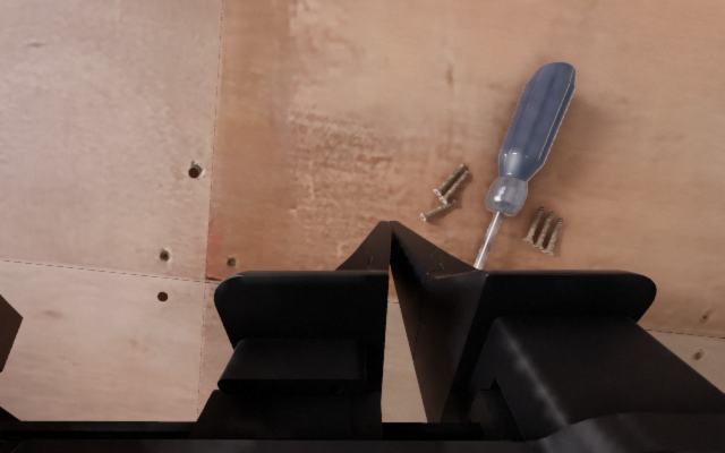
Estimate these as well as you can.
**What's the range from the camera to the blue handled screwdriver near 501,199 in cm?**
Roughly 14.8 cm.

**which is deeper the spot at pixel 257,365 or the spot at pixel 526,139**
The spot at pixel 526,139.

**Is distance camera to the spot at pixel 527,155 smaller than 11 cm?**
No.

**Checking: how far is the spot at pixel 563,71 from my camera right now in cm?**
Roughly 13.8 cm.

